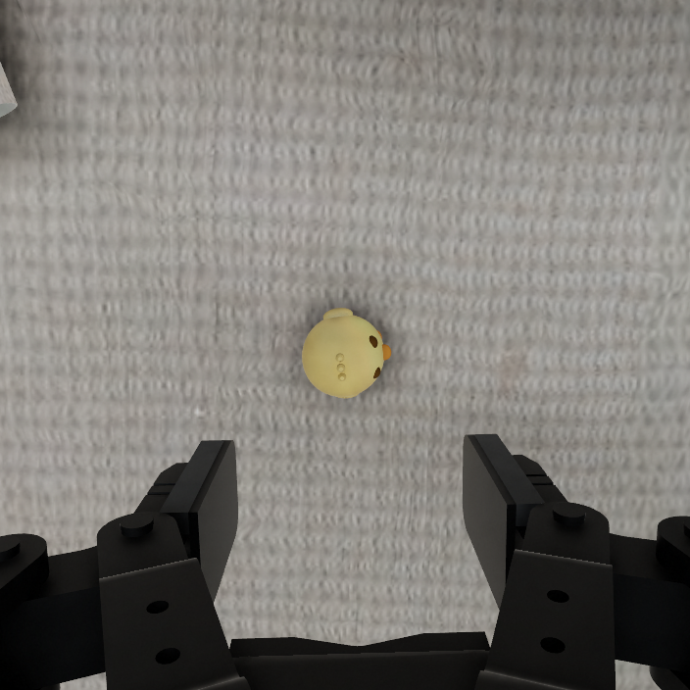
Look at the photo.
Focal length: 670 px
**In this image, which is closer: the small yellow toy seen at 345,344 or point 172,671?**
point 172,671

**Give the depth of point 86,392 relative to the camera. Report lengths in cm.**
30

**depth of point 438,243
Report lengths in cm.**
28

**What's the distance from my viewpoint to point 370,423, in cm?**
30

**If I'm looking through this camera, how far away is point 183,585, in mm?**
83

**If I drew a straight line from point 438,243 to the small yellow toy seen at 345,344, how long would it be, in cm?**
6

